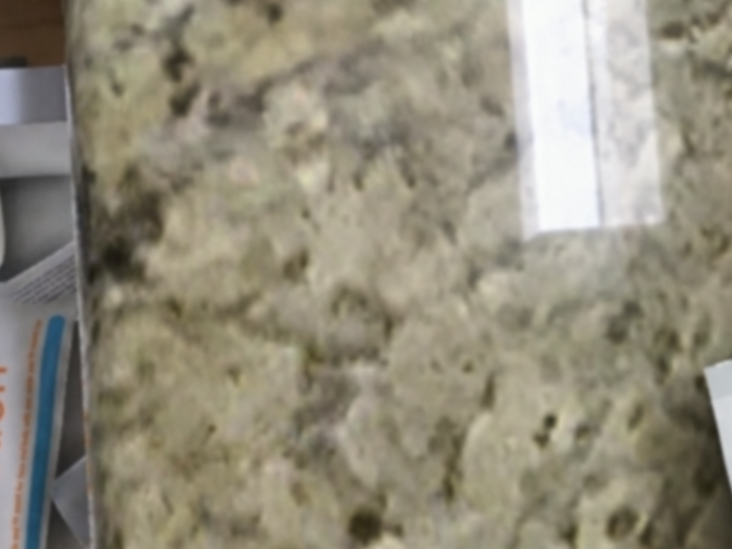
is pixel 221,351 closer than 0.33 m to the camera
yes
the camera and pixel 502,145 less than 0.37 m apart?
yes
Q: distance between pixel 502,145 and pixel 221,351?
roughly 0.073 m
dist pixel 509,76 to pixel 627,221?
roughly 0.039 m
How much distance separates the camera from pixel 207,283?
roughly 0.204 m
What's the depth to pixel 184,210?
roughly 0.205 m
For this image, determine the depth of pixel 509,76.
roughly 0.218 m
